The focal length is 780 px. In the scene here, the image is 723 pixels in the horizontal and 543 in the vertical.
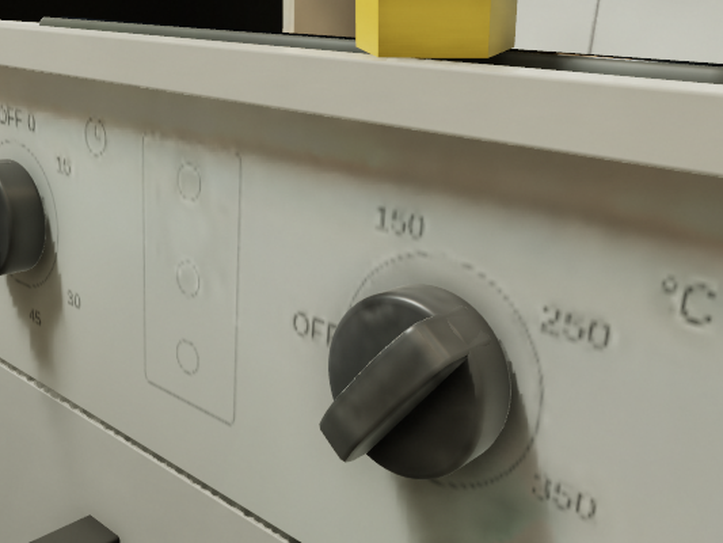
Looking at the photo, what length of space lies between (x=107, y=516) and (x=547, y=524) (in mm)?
177

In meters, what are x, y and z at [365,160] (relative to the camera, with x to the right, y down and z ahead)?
(0.001, -0.024, 0.173)

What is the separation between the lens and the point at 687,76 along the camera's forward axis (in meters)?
0.160

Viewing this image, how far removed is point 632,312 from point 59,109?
191mm

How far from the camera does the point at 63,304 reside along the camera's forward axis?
10.61 inches

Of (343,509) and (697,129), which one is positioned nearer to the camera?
(697,129)

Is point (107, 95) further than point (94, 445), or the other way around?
point (94, 445)

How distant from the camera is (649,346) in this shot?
13.9cm

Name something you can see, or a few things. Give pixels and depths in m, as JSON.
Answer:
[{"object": "oven knob", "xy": [400, 410], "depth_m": 0.151}]

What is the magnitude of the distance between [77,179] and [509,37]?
0.468ft

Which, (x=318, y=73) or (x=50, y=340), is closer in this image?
(x=318, y=73)

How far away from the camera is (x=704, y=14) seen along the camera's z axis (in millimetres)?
364

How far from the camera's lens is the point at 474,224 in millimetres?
158

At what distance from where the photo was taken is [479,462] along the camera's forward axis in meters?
0.167

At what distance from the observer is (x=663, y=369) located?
0.452 feet

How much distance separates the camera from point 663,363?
0.452ft

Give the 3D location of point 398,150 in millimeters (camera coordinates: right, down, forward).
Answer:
(8, -26, 166)

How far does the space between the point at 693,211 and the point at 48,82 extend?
20.3cm
